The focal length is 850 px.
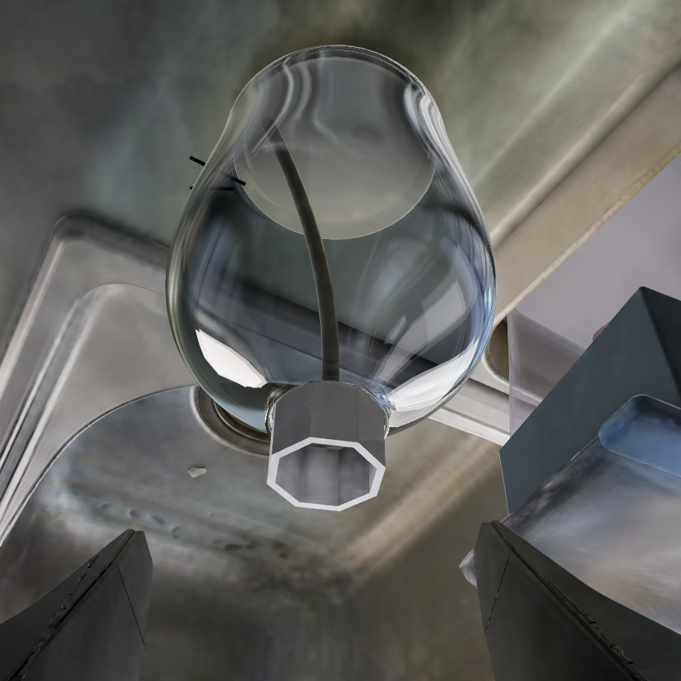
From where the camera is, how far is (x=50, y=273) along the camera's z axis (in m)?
0.254

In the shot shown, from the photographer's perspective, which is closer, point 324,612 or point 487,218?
point 487,218

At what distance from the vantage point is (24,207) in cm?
24.6

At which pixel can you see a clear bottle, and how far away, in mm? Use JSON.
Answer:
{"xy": [293, 329], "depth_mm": 154}

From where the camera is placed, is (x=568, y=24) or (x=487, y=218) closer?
(x=568, y=24)

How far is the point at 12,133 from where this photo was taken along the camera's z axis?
23.0 cm

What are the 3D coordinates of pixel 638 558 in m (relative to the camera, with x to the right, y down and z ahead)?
(0.056, 0.041, 0.161)

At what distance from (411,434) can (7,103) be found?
414mm

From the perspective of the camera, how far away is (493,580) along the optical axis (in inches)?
5.31

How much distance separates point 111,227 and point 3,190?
0.031 m

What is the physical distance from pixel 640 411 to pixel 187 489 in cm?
54.1

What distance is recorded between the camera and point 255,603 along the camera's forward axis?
0.696m

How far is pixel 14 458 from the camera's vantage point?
0.329 metres

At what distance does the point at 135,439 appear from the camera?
1.969 feet

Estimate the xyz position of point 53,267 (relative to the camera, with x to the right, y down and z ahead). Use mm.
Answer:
(-85, -22, 253)

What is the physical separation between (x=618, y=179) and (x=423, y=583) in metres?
0.451

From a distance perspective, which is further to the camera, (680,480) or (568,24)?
(568,24)

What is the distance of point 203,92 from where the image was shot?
0.726 feet
